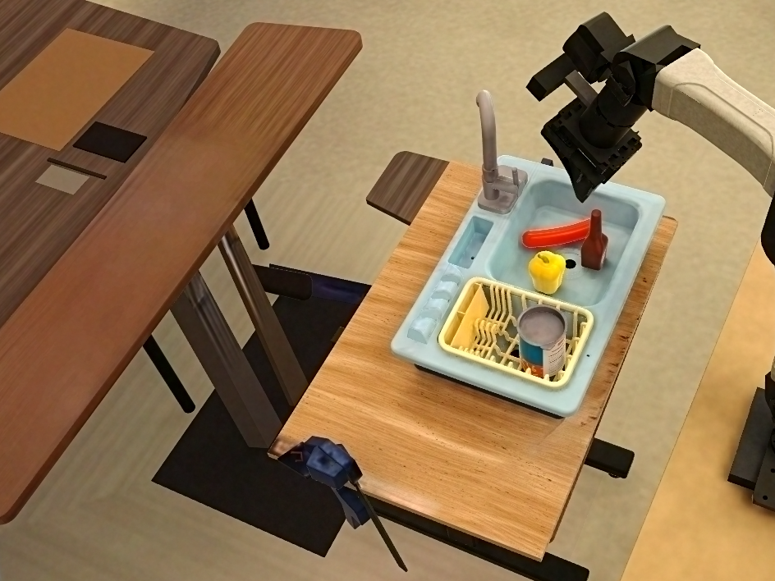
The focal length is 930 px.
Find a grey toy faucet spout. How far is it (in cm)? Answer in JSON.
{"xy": [483, 105], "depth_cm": 128.1}
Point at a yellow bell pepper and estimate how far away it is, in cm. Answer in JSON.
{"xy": [547, 275], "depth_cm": 130.2}
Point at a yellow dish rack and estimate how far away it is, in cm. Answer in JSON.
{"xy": [472, 320], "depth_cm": 128.0}
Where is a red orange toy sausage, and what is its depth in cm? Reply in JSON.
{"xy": [530, 239], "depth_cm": 138.0}
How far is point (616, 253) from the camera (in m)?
1.385
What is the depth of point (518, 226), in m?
1.394
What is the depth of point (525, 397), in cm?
118.7
